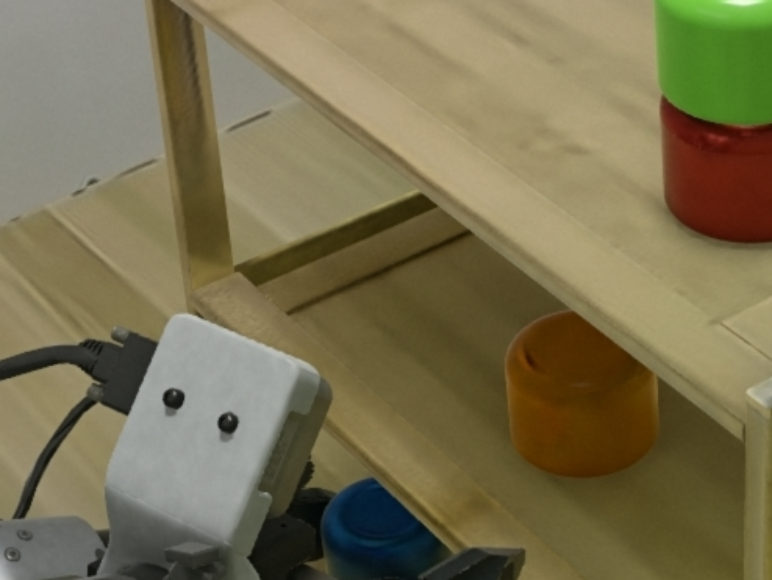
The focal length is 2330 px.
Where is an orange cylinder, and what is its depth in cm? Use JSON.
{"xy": [544, 446], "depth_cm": 79.3}
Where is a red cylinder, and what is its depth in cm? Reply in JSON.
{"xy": [719, 183], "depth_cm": 65.5}
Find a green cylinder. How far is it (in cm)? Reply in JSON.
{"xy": [710, 72], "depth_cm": 63.8}
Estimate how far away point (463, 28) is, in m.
0.787
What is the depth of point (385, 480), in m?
0.806
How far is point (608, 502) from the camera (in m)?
0.785
